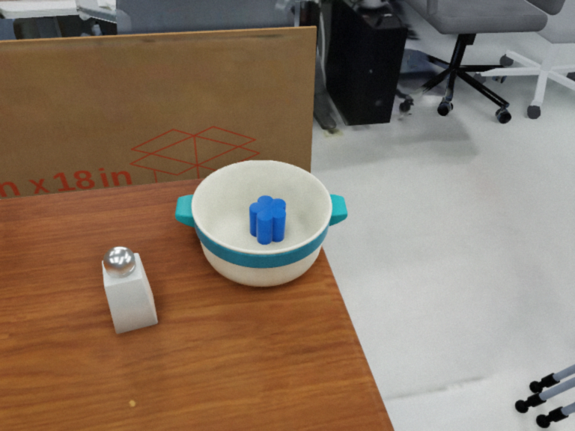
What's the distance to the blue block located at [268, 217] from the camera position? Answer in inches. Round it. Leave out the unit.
18

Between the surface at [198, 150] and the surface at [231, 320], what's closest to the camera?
surface at [231, 320]

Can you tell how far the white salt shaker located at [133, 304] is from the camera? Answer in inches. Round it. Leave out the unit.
15

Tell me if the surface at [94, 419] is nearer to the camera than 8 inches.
nope

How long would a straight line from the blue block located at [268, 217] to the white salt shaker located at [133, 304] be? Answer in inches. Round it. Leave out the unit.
6

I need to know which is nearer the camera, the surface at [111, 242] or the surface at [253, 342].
surface at [253, 342]

